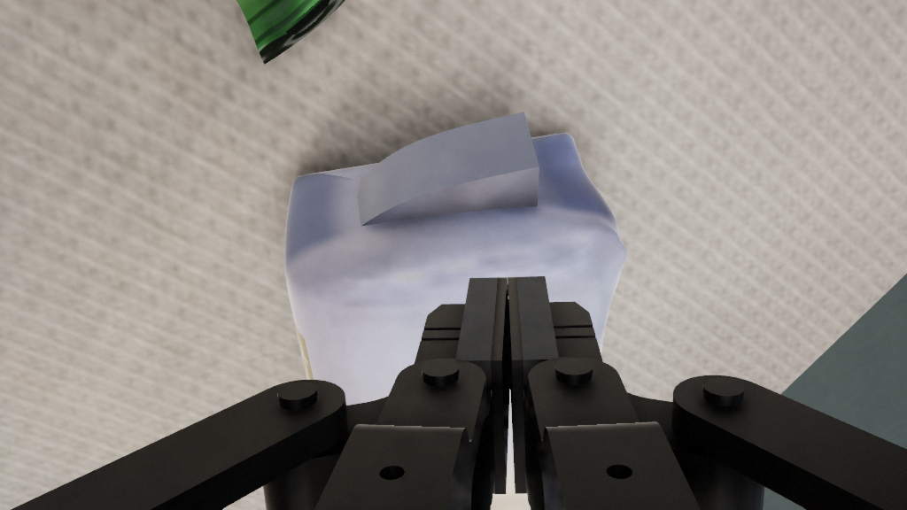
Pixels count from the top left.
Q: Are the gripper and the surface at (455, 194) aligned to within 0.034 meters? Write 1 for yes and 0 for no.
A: 1
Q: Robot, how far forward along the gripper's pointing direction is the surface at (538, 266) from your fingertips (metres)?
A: 0.076 meters
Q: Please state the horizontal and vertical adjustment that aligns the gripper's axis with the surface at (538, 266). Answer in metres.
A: right by 0.008 meters, down by 0.013 meters
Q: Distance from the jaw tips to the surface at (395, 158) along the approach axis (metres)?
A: 0.127 meters
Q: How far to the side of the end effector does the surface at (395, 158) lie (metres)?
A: left by 0.037 meters
